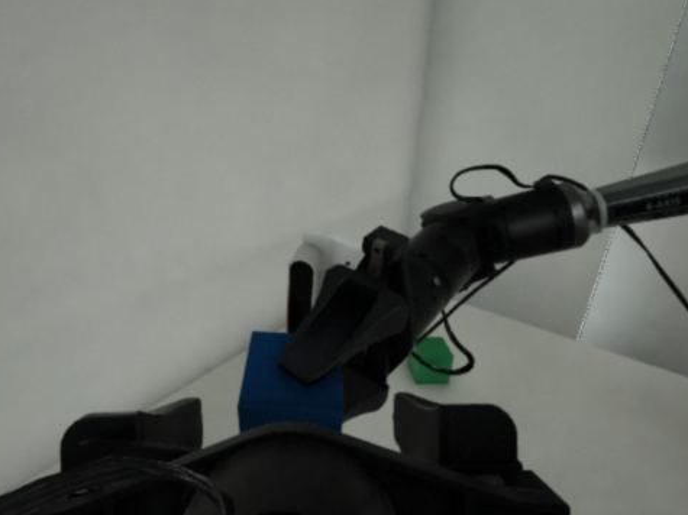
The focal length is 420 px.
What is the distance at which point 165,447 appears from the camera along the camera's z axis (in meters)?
0.119

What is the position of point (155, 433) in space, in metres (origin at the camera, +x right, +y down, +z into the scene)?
(-0.064, 0.060, 0.139)

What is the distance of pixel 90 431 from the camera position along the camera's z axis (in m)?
0.123

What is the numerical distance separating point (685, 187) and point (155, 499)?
40.0cm

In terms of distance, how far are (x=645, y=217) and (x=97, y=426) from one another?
0.395 meters

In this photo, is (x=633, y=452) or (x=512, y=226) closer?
(x=512, y=226)

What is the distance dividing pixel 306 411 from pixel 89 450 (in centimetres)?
9.9

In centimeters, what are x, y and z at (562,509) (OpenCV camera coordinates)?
(5.6, 6.5, 11.4)

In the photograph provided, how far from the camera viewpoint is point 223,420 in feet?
1.758

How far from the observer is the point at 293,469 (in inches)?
3.64

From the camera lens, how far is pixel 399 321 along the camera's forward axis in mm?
239

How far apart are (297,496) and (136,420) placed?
2.75 inches

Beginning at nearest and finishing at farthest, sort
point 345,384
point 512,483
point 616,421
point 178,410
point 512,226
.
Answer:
point 512,483 < point 178,410 < point 345,384 < point 512,226 < point 616,421

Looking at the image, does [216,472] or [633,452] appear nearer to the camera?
[216,472]

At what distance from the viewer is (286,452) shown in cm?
10.1

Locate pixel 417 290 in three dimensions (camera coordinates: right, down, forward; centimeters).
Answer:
(4.8, 2.2, 28.5)

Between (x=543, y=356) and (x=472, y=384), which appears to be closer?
(x=472, y=384)

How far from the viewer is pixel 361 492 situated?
9.4cm

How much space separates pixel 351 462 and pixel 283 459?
0.019 meters

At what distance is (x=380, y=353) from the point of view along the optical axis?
275 millimetres

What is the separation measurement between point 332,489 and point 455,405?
6.0cm

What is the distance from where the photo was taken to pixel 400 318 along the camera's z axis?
23.8cm

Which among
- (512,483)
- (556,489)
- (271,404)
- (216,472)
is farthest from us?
(556,489)
